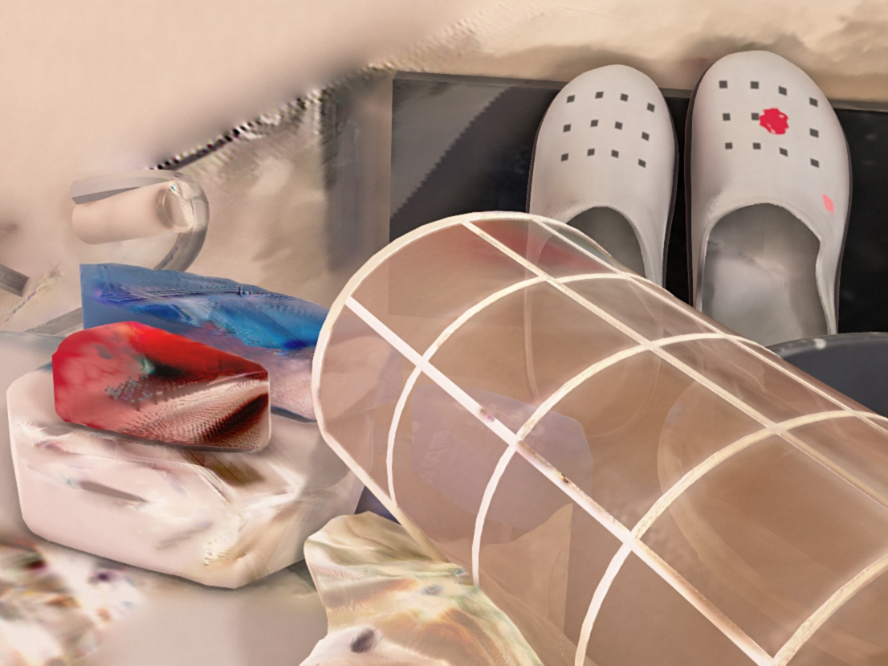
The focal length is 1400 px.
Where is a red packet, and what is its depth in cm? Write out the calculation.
Position in the image: (187, 377)
Opposite edges: (52, 362), (270, 406)
Apparent size = sqrt((270 - 52)^2 + (406 - 362)^2) = 222 px
Actual size ≈ 13.9 cm
Depth = focal length * actual size / apparent size = 1400 * 13.9 / 222 = 87.7 cm
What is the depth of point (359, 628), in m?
0.620
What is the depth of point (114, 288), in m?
0.949
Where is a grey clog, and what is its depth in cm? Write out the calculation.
Position in the image: (756, 132)
Opposite edges: (685, 198), (851, 198)
Apparent size = 851 - 685 = 166 px
Actual size ≈ 11.1 cm
Depth = focal length * actual size / apparent size = 1400 * 11.1 / 166 = 93.6 cm
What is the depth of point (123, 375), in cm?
84.5
